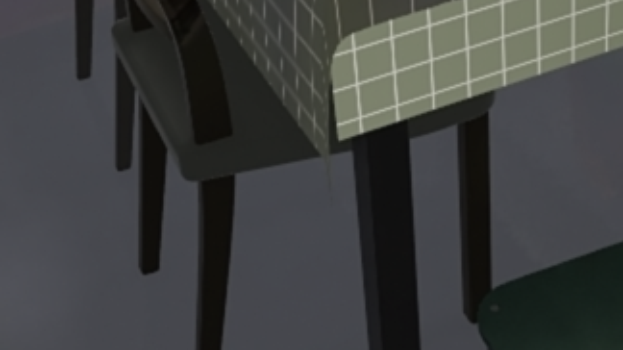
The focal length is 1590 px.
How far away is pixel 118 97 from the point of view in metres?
2.521

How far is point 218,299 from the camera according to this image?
6.895 ft

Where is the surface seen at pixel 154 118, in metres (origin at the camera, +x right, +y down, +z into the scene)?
(-0.200, -0.072, 2.023)

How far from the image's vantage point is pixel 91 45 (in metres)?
2.783

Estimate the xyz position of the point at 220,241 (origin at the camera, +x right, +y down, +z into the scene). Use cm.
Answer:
(-11.7, 8.5, 204.5)

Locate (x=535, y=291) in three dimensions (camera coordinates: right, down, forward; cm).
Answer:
(27.5, 14.3, 196.9)

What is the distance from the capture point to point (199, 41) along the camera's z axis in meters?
1.854

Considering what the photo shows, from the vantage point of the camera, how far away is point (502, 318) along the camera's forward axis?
1.938 meters

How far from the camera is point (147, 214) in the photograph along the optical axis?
233.8 centimetres

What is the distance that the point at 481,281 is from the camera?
2.220 m

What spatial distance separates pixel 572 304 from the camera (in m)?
1.946

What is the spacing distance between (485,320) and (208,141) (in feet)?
1.311

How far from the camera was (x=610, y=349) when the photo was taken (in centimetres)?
188.4
